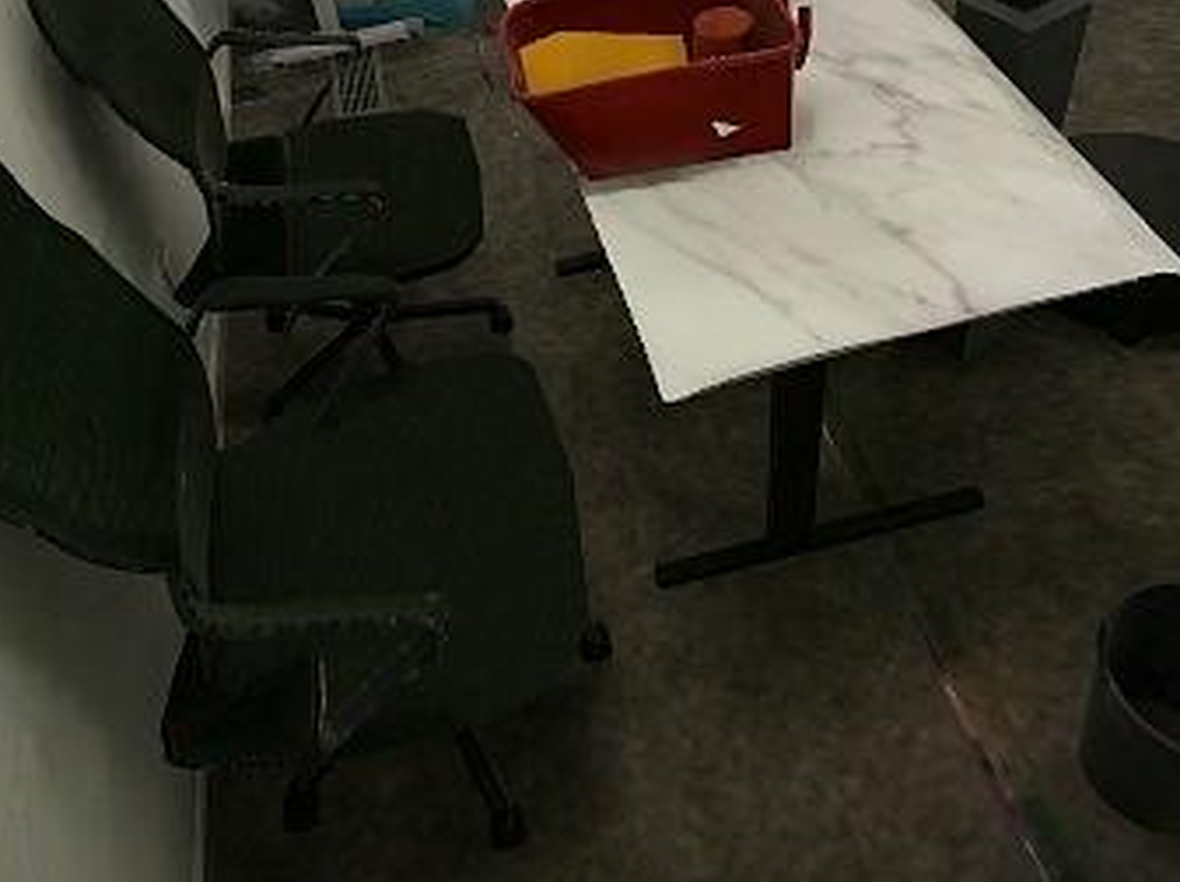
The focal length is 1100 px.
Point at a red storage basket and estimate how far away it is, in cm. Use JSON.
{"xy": [733, 92], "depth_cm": 138.1}
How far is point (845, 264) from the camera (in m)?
1.301
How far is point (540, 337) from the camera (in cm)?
228.8
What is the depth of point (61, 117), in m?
1.671
